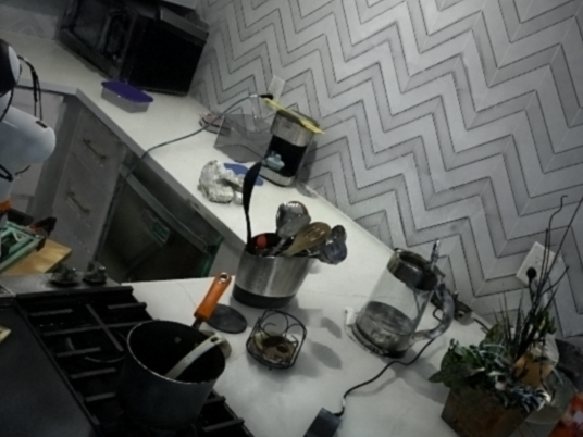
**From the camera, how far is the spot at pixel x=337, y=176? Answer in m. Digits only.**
2.59

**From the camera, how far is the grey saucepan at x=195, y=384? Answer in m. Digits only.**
1.08

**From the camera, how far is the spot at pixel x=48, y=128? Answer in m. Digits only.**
1.56

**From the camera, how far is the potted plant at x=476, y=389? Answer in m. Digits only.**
1.47

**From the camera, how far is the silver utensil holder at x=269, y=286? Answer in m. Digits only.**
1.65

